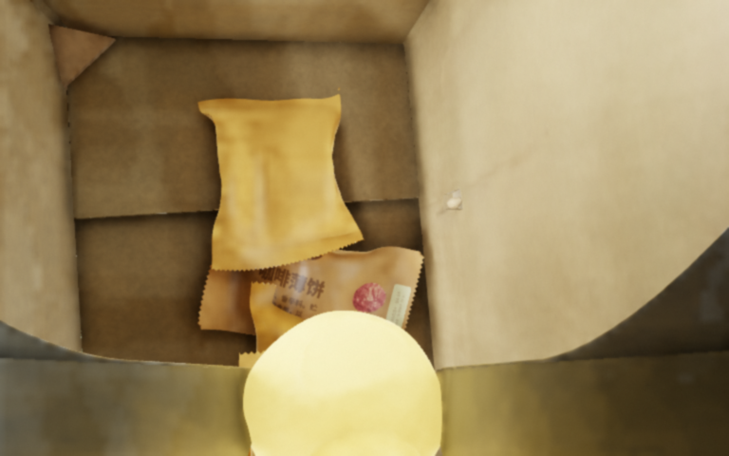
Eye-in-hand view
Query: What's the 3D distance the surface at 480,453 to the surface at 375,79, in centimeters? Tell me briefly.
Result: I'd say 20 centimeters.
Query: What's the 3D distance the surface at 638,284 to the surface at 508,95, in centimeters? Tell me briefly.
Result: I'd say 7 centimeters.
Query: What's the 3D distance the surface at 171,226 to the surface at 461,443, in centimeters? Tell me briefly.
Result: I'd say 18 centimeters.
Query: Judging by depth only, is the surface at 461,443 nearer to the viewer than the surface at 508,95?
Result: yes
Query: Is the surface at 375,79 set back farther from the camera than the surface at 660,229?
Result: yes
